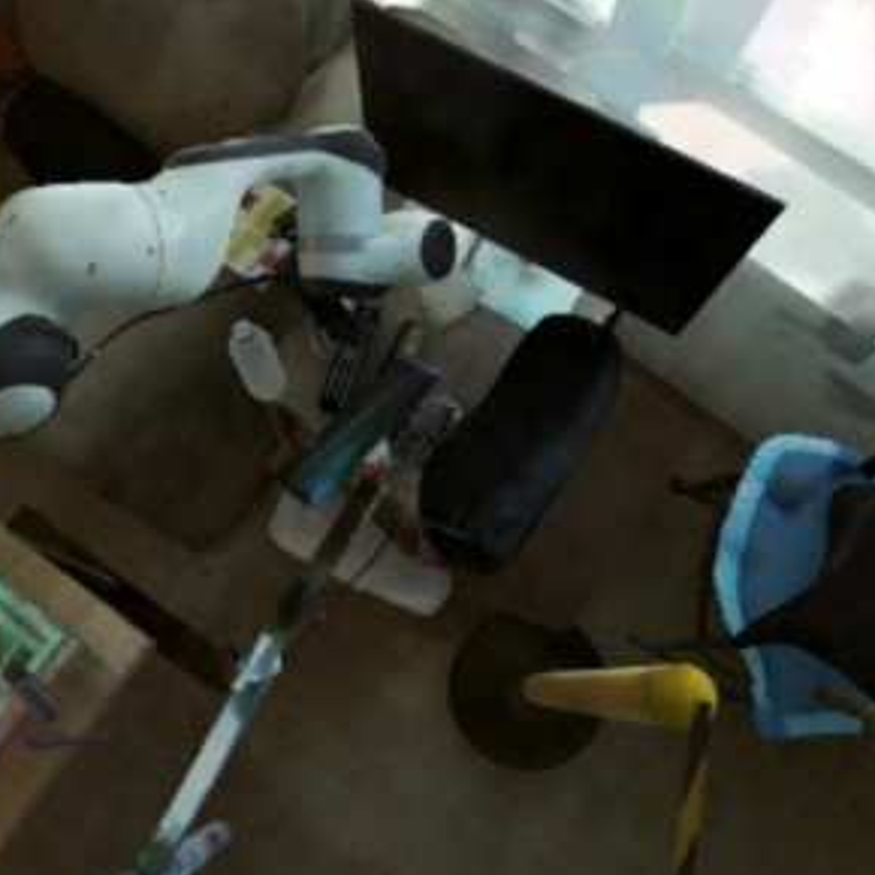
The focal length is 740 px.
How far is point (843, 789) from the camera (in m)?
1.655
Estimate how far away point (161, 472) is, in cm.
129.4
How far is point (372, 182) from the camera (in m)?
0.806
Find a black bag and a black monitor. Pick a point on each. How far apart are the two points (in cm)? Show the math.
Black bag: pixel (577, 366), depth ≈ 107.2 cm
Black monitor: pixel (632, 239), depth ≈ 99.9 cm
Gap across the image ≈ 16.9 cm
Depth gap = 107.2 - 99.9 = 7.3 cm
Distance = sqrt(gap across the image^2 + depth gap^2) = sqrt(16.9^2 + 7.3^2) = 18.4 cm
